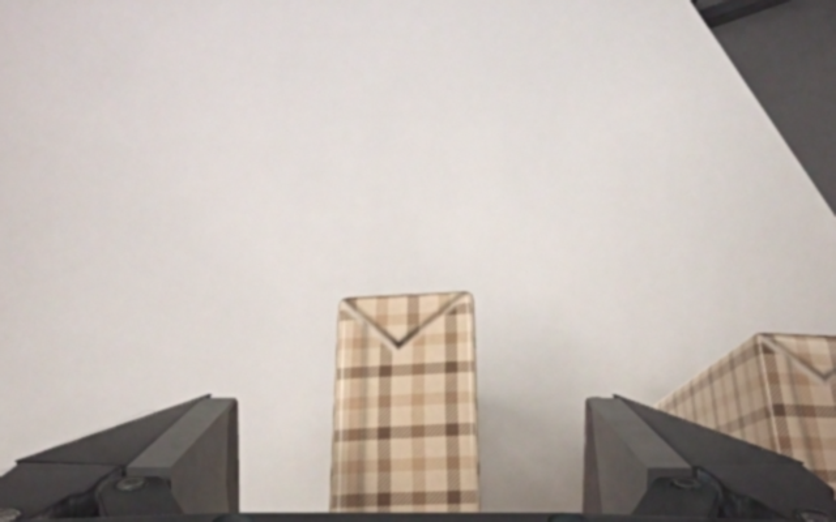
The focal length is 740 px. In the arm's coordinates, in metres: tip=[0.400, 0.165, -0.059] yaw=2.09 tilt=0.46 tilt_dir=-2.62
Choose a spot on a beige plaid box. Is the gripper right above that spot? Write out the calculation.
Beige plaid box: pixel (393, 467)
Going straight down, the gripper lands at: (412, 466)
Offset right in the image ≈ -0.004 m
Offset up in the image ≈ -0.001 m
Image right, in the arm's axes = (cos(yaw), sin(yaw)) = (cos(2.09), sin(2.09)) = (-0.496, 0.868)
Image up, in the arm's axes = (-sin(yaw), cos(yaw)) = (-0.868, -0.496)
Move = offset right × image right + offset up × image up = -0.004 × (-0.496, 0.868) + (-0.001) × (-0.868, -0.496) = (0.003, -0.003) m
Target = tip + move = (0.400, 0.165) + (0.003, -0.003) = (0.403, 0.162) m
Distance to move = √(0.003² + (-0.003)²) = 0.004 m
Lined up (within 0.02 m)? 0.004 < 0.02, so yes
